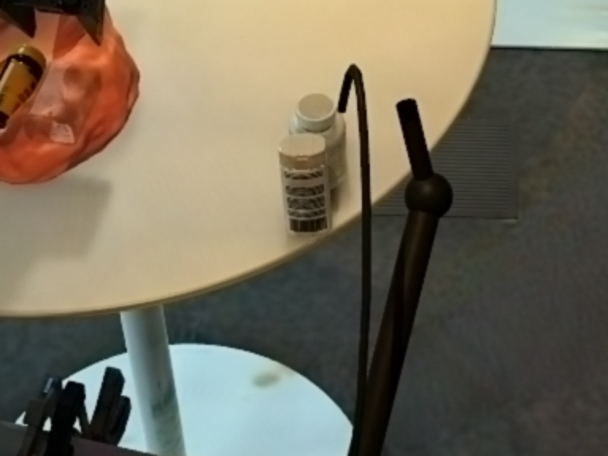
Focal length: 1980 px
From where the camera stands, is the surface at (478, 59) or the surface at (481, 353) closer?

surface at (478, 59)

Depth check: which is nearer the camera, the white bottle at (315, 220) or the surface at (343, 385)?

white bottle at (315, 220)

What's the camera's distance to the surface at (445, 415) (meters)? No need to be exact.

3.1

How much is the distance from the white bottle at (315, 220) to the surface at (545, 423) (meters)? No need to be exact.

1.2

Say the depth of the surface at (545, 423). (in meters) No need to be exact.

3.1

